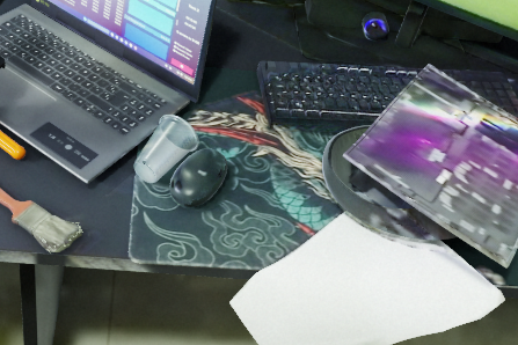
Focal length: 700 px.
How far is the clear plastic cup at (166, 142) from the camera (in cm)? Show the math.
Physical size ≈ 10.0 cm
Edge pixels: (134, 169), (189, 124)
Size in pixels = √((189 - 134)² + (169 - 124)²) = 71 px
Depth = focal length × physical size / size in pixels = 700 × 10.0 / 71 = 98.6 cm
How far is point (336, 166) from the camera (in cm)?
101.8
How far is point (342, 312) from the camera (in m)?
0.903
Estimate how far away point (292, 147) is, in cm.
107.7
